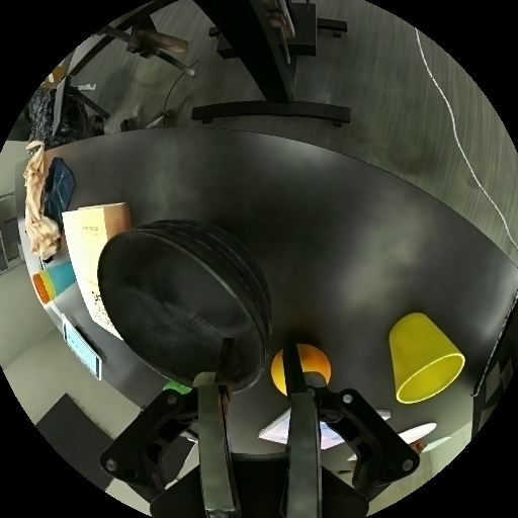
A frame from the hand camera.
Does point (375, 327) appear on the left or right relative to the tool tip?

Going by the photo, right.

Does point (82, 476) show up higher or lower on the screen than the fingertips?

In the picture, point (82, 476) appears lower than the fingertips.

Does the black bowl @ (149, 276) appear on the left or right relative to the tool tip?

Going by the photo, left.

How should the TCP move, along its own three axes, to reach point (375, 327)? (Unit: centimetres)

In the end effector's frame, the offset from the fingertips to point (375, 327) is 13.7 centimetres right, 4.4 centimetres down and 5.6 centimetres forward.

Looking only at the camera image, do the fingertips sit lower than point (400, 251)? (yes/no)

Yes.

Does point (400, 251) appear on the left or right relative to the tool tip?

Going by the photo, right.

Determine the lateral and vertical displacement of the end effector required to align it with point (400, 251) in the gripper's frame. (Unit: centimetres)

Move the gripper 13.8 centimetres right and 5.0 centimetres up.

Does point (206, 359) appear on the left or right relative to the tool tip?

Going by the photo, left.

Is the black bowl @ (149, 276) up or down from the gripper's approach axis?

The gripper should go up.

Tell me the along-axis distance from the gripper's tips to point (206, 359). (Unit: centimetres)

Something like 4.3 centimetres.

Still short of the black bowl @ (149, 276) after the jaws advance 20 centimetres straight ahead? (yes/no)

No.

